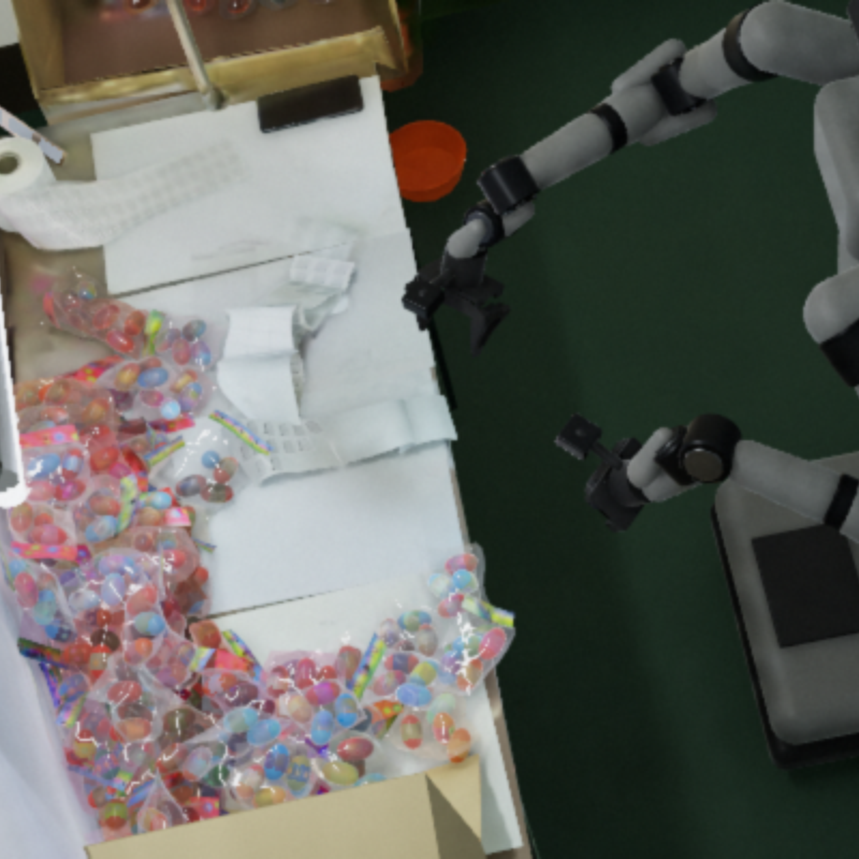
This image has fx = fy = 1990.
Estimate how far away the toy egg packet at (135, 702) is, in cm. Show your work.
Actual size ≈ 9.5 cm
Endpoints: (96, 679), (163, 719)
Apparent size = √((163 − 96)² + (719 − 679)²) = 78 px
Distance from the camera = focal length × actual size / apparent size = 1990 × 9.5 / 78 = 242.4 cm
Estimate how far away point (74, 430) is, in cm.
268.4
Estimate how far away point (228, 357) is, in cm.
282.8
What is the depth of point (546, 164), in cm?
253.3
